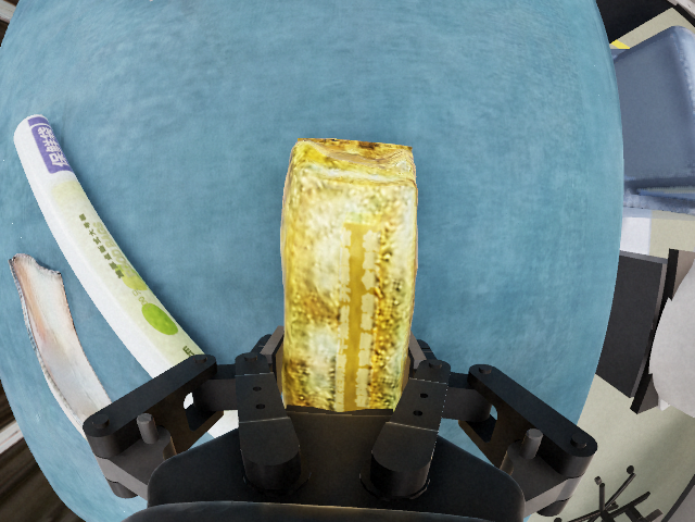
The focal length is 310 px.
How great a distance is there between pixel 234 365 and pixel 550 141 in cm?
22.8

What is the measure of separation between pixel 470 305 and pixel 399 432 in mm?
144

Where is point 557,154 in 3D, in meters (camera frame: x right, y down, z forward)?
(0.145, -0.073, 0.171)

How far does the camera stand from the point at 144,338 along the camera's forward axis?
0.507 ft

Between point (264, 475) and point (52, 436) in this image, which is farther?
point (52, 436)

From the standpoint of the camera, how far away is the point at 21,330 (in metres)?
0.20

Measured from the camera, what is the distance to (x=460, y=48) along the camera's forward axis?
0.532 feet

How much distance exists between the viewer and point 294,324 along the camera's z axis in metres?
0.11

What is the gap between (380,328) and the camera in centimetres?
11.3

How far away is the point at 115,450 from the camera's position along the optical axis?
0.05 meters

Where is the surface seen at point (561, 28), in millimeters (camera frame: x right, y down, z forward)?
(172, -185, 155)

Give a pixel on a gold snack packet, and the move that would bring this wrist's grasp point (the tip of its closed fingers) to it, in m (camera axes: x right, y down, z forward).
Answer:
(327, 199), offset (-0.005, -0.066, -0.039)

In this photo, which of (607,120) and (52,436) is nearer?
(607,120)

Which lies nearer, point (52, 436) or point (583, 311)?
point (583, 311)

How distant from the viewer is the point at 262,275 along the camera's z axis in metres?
0.18

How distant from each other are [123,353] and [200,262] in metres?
0.11

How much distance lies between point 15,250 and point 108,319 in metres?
0.20

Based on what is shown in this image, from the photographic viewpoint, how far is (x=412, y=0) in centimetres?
15.7
